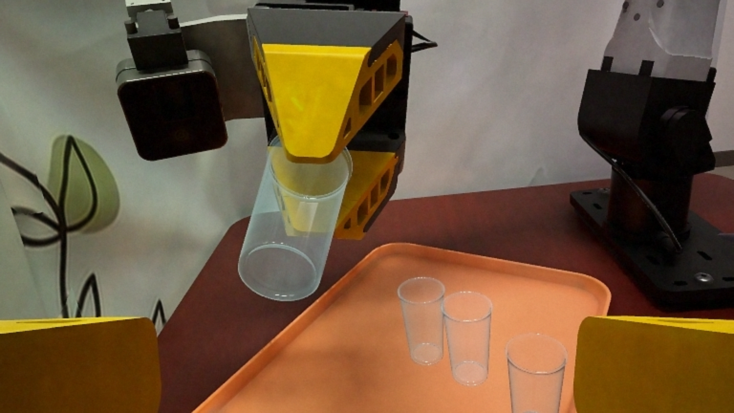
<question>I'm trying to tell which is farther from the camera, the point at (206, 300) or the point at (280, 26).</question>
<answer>The point at (206, 300).</answer>
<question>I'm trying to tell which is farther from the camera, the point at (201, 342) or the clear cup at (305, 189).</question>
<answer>The point at (201, 342).</answer>
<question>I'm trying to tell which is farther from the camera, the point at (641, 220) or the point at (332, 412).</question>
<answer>The point at (641, 220).</answer>
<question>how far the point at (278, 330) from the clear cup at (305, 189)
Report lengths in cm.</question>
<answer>Estimated: 28.0 cm.</answer>
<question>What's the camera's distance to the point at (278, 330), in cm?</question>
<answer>Its depth is about 39.9 cm.</answer>
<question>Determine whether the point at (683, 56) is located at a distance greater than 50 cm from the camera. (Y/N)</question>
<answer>N.</answer>
